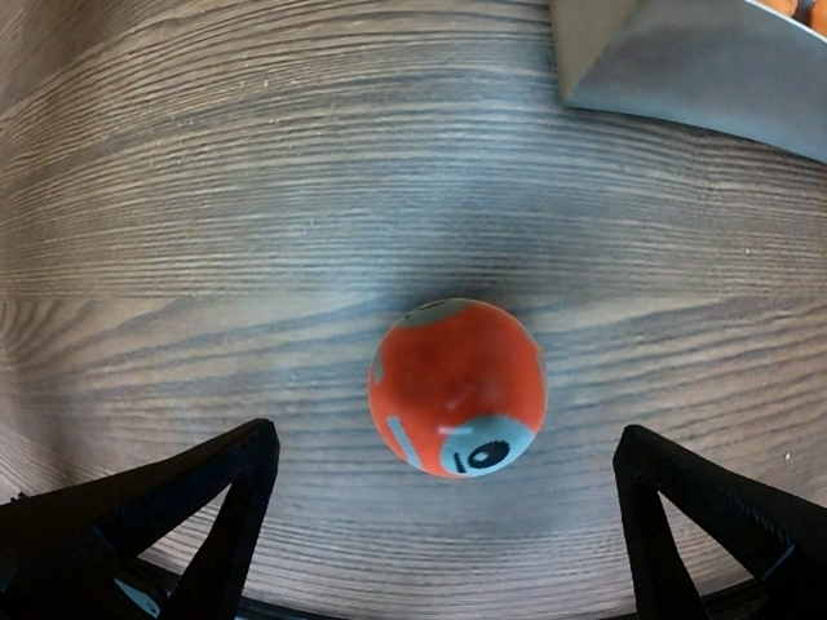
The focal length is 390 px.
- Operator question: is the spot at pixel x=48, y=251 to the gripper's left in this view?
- Yes
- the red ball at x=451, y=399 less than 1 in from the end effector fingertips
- Yes
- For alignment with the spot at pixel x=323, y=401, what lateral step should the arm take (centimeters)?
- Should be 5.3 cm left.
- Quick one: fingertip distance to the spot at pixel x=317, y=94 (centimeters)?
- Distance is 14.4 cm.
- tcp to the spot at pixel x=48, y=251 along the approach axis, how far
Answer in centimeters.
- Approximately 8.4 cm.
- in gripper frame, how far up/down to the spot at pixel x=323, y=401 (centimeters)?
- Move the gripper 3.1 cm down.
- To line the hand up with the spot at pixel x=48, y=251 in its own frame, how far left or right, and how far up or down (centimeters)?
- Shift 25.4 cm left and 3.7 cm up.
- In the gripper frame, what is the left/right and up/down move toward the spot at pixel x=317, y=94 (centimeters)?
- Move 5.6 cm left and 9.7 cm up.
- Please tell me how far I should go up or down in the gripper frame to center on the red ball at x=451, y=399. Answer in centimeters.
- The gripper should go 1.0 cm up.
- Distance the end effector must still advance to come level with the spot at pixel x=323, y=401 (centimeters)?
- 6.1 cm in the pointing direction.
